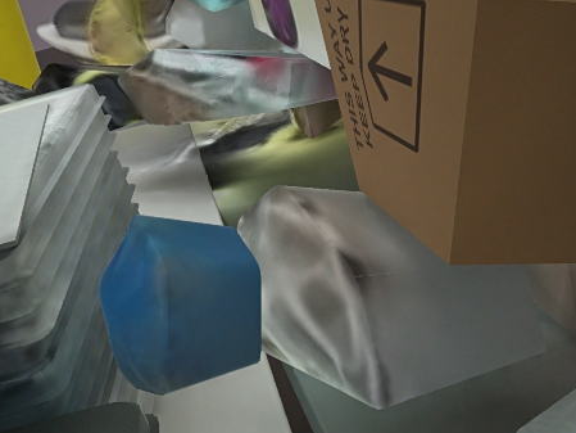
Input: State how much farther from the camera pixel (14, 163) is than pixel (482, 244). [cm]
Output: about 8.8 centimetres
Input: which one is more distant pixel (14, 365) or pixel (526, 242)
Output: pixel (14, 365)
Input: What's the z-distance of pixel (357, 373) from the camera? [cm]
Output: about 27.6 centimetres
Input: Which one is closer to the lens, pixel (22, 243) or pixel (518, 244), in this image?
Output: pixel (518, 244)
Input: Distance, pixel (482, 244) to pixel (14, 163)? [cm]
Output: about 16.8 centimetres
